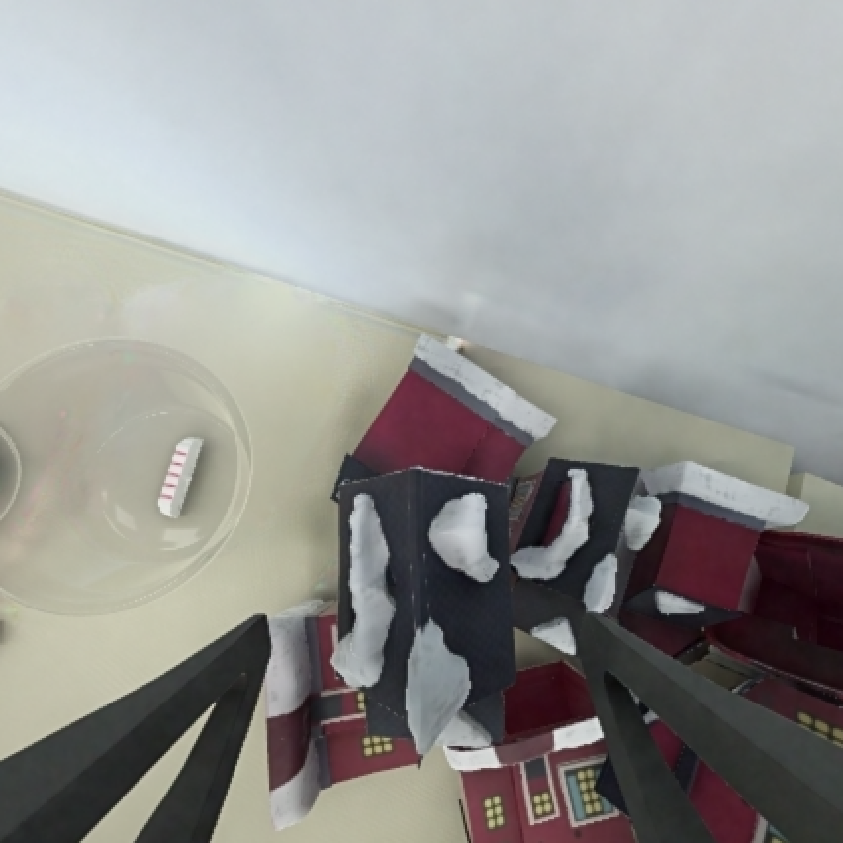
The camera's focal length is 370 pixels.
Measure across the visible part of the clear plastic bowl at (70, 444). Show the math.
Physical size ≈ 14.5 cm
Opposite edges: (39, 356), (160, 598)
Apparent size = √((160 − 39)² + (598 − 356)²) = 271 px
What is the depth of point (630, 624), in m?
0.197
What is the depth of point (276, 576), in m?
0.244
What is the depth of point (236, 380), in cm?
26.3
